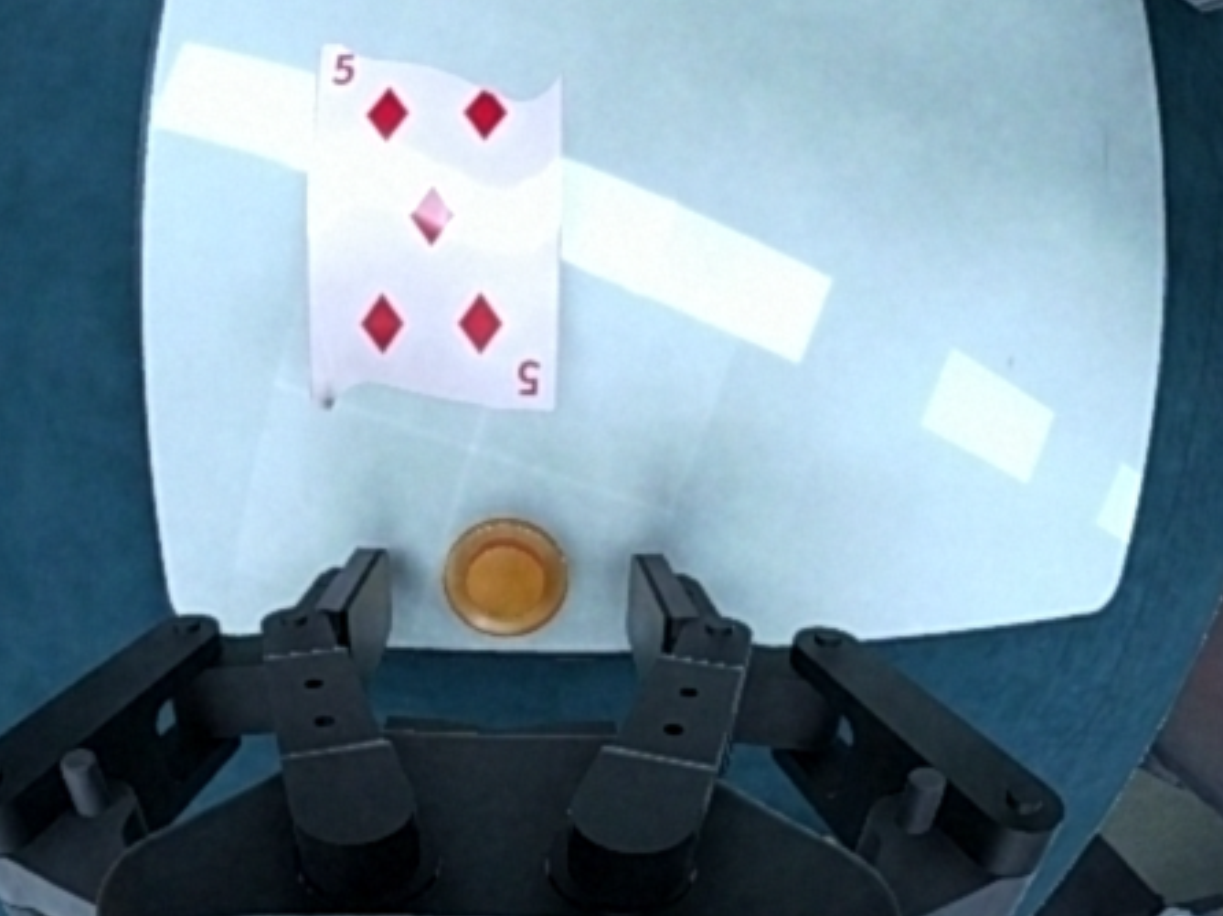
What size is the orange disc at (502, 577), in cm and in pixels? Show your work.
Real size ≈ 2.8 cm
Endpoints: (444, 577), (566, 577)
Size in pixels = 566 - 444 = 122 px
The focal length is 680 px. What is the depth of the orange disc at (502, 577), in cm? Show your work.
Distance = focal length · real size / size in pixels = 680 · 2.8 / 122 = 15.6 cm
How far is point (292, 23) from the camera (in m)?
0.13
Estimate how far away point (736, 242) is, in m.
0.15
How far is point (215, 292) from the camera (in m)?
0.14
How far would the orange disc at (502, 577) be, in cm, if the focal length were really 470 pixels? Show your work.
Distance = focal length · real size / size in pixels = 470 · 2.8 / 122 = 10.8 cm
